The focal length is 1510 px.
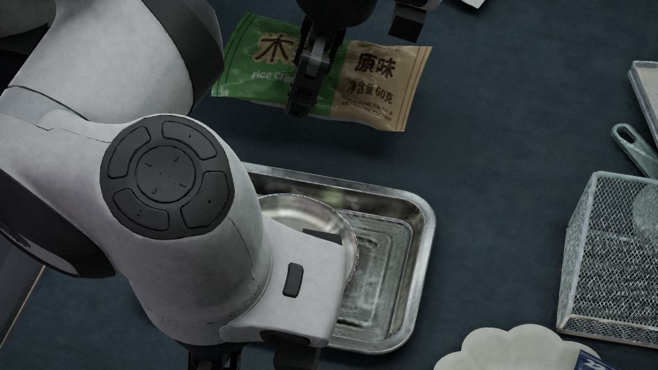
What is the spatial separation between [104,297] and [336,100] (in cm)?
27.9

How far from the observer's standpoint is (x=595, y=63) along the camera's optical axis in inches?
59.58

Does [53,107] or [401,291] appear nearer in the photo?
[53,107]

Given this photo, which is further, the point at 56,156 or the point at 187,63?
the point at 187,63

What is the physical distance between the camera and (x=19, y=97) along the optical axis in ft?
2.803

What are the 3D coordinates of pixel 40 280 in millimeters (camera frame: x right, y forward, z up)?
(-255, 1335, -85)

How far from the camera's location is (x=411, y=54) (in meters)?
1.431

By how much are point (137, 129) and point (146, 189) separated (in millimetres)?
34

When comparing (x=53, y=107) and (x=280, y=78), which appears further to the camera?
(x=280, y=78)

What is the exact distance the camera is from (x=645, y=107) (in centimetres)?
142.6

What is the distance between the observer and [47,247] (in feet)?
2.758

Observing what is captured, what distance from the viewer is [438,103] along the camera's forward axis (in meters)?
1.476

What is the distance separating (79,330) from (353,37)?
43.2 centimetres

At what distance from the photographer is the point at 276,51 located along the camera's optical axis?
1405 millimetres

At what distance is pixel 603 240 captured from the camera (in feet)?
4.499

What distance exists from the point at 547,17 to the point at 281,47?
312 millimetres

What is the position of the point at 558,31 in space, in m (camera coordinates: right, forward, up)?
(0.234, 1.541, 0.157)
